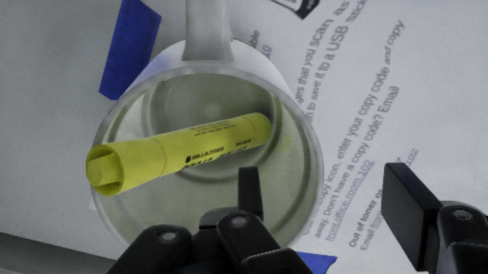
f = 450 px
Relative to the end effector, the yellow marker at 190,154 falls on the left.
To line the gripper up with pixel 247,4, it should move two centimetres to the left and six centimetres up.
For a straight-on approach to pixel 66,87, shift the end effector thirteen centimetres to the left and one centimetre up.
